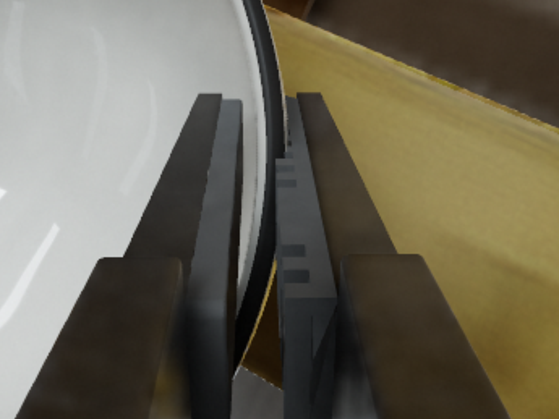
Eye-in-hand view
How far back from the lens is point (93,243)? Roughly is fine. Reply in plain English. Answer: Maybe 13 centimetres.
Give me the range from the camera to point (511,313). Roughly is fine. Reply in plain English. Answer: Depth: 14 centimetres.
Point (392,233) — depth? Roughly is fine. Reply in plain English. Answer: Close to 15 centimetres.
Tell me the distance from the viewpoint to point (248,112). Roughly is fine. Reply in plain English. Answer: That's 10 centimetres.
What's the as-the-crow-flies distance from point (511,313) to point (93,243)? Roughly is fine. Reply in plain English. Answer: They're about 9 centimetres apart.
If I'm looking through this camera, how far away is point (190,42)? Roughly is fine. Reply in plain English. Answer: Looks like 12 centimetres.
